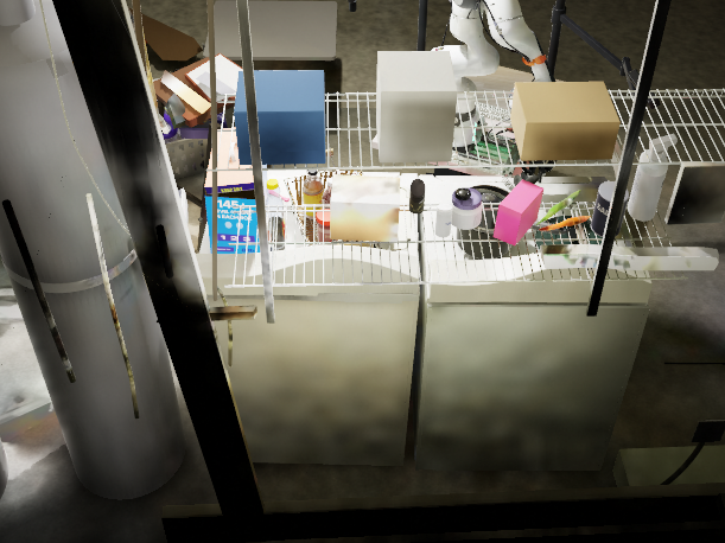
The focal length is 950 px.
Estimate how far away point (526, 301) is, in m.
2.849
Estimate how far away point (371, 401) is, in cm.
317.8
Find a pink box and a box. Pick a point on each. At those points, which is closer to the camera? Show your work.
Pink box: at (513, 212), depth ≈ 251.5 cm
Box: at (430, 114), depth ≈ 213.2 cm
Depths: 213.2 < 251.5
Answer: box
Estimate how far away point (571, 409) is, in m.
3.201
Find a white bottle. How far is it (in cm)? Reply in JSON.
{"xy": [643, 211], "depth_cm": 266.1}
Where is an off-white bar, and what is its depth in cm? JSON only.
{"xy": [684, 256], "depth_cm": 253.2}
